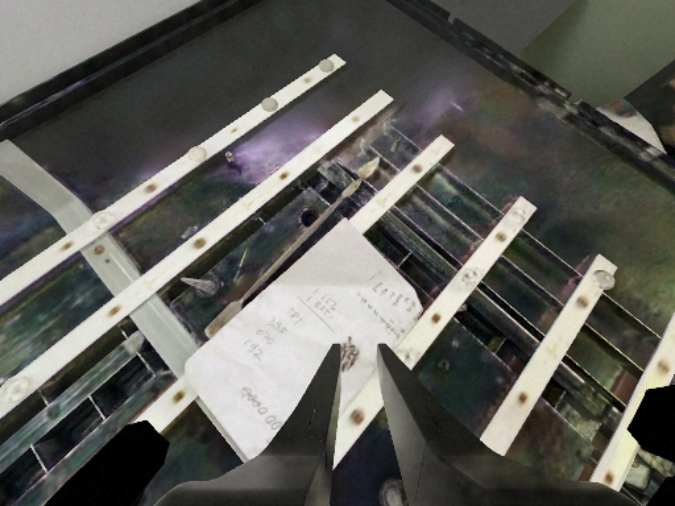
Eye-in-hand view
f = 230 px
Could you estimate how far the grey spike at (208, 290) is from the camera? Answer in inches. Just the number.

6.6

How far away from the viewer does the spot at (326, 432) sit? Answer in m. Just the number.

0.065

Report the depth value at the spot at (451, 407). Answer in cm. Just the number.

15.7

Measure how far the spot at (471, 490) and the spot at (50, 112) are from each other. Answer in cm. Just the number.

31.6

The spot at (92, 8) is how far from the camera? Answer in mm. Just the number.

189

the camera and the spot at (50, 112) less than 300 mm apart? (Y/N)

Y

